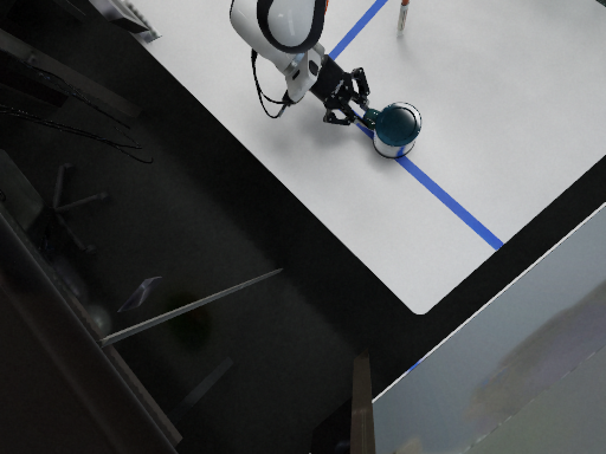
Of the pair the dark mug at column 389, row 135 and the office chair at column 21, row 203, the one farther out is the office chair.
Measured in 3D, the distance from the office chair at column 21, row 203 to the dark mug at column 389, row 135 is 179.2 centimetres.
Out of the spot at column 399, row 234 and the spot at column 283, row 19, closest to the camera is the spot at column 283, row 19.
